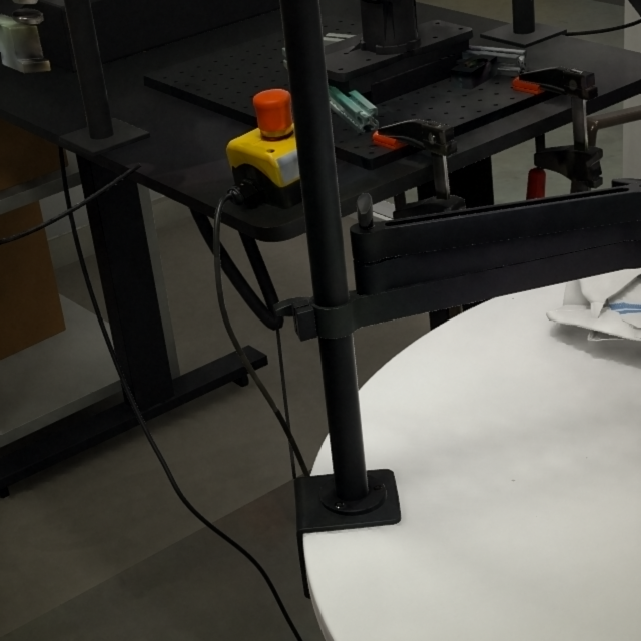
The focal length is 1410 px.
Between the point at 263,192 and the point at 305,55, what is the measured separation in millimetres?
406

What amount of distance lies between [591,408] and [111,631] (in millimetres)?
1111

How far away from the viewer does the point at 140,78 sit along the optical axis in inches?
70.61

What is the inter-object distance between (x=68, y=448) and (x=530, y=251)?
1.562 m

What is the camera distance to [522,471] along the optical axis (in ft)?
3.928

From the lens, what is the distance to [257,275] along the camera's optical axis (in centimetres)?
160.9

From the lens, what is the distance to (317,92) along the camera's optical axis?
3.282 feet

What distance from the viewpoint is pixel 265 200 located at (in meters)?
1.390

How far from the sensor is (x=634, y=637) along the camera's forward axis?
100.2cm

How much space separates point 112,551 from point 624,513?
135.0 cm

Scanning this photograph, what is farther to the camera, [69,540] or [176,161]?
[69,540]

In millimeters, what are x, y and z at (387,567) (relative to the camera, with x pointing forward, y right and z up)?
(1100, 52, -193)

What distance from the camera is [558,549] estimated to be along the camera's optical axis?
109.9cm

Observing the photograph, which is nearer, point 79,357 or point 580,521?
point 580,521

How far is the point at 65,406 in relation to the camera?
2573mm

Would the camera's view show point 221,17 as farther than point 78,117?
Yes

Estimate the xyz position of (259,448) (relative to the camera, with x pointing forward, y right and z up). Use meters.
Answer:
(2.560, -0.110, -0.233)
